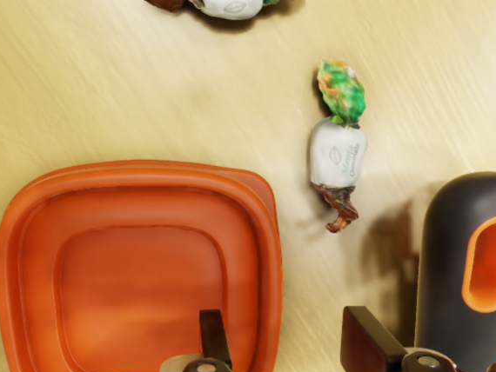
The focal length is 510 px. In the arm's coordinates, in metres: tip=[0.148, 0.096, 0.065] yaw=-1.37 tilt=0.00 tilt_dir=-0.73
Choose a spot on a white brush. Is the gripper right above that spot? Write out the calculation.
White brush: pixel (470, 330)
Where the gripper would land: (261, 290)
Gap right in the picture ≈ 0.072 m
Gap up in the picture ≈ -0.007 m
Picture right, in the arm's axes = (cos(yaw), sin(yaw)) = (cos(-1.37), sin(-1.37)) = (0.199, -0.980)
Picture up, in the arm's axes = (-sin(yaw), cos(yaw)) = (0.980, 0.199)
Move = gap right × picture right + gap up × picture up = 0.072 × (0.199, -0.980) + (-0.007) × (0.980, 0.199) = (0.007, -0.072) m
Target = tip + move = (0.148, 0.096) + (0.007, -0.072) = (0.155, 0.024) m
Distance to move = √(0.007² + (-0.072)²) = 0.072 m
Lined up (within 0.02 m)? 0.072 ≥ 0.02, so no
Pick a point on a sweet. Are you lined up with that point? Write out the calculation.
Sweet: pixel (346, 154)
Where the gripper would land: (261, 290)
Gap right in the picture ≈ 0.029 m
Gap up in the picture ≈ 0.056 m
Picture right, in the arm's axes = (cos(yaw), sin(yaw)) = (cos(-1.37), sin(-1.37)) = (0.199, -0.980)
Picture up, in the arm's axes = (-sin(yaw), cos(yaw)) = (0.980, 0.199)
Move = gap right × picture right + gap up × picture up = 0.029 × (0.199, -0.980) + 0.056 × (0.980, 0.199) = (0.061, -0.017) m
Target = tip + move = (0.148, 0.096) + (0.061, -0.017) = (0.209, 0.079) m
Distance to move = √(0.061² + (-0.017)²) = 0.063 m
Lined up (within 0.02 m)? 0.063 ≥ 0.02, so no
